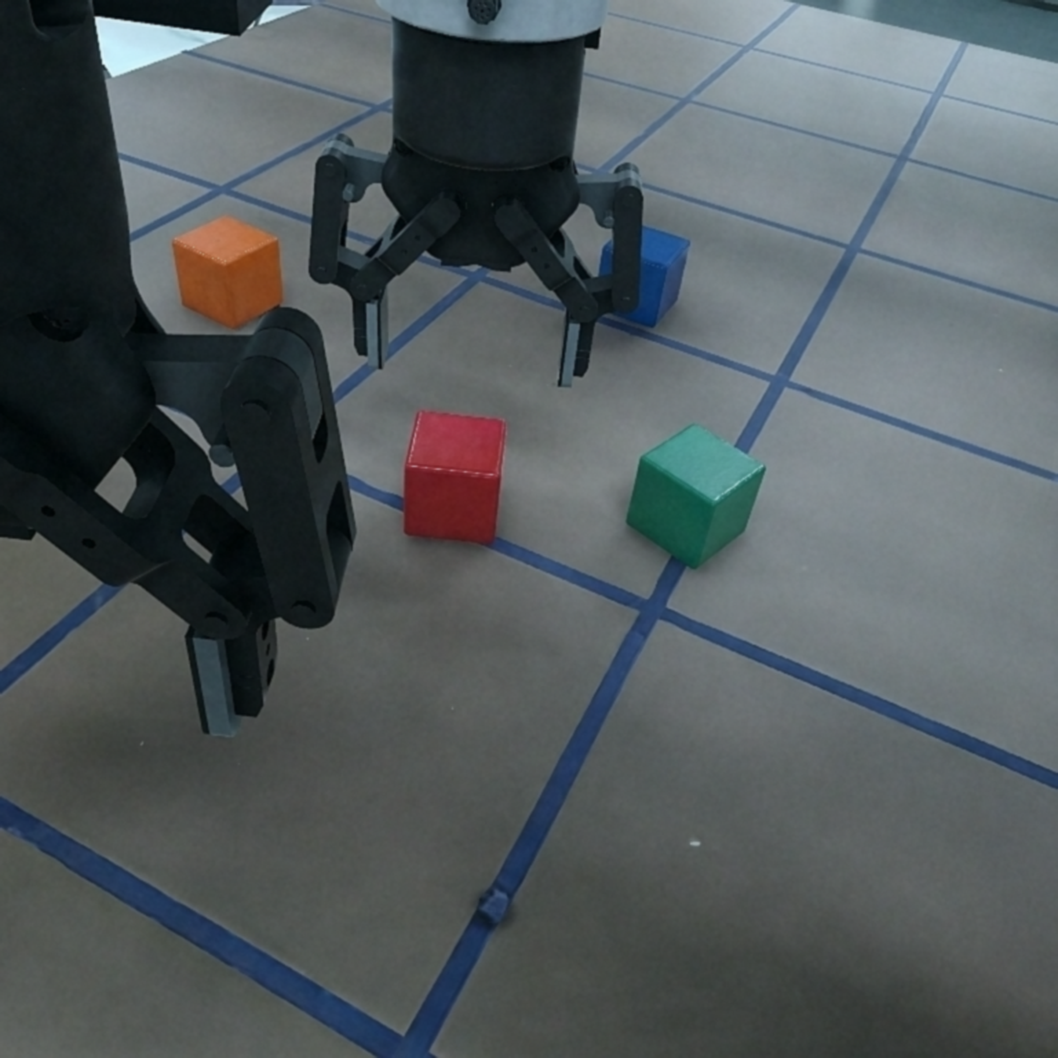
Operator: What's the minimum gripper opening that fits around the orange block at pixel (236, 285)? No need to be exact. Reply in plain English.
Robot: The real-world width of the orange block at pixel (236, 285) is close to 7 centimeters.
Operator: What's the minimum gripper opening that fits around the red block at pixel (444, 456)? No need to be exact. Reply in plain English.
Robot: The real-world width of the red block at pixel (444, 456) is close to 5 centimeters.
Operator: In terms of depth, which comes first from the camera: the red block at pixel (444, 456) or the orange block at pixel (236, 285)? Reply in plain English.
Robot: Between the red block at pixel (444, 456) and the orange block at pixel (236, 285), the lens is nearest to the red block.
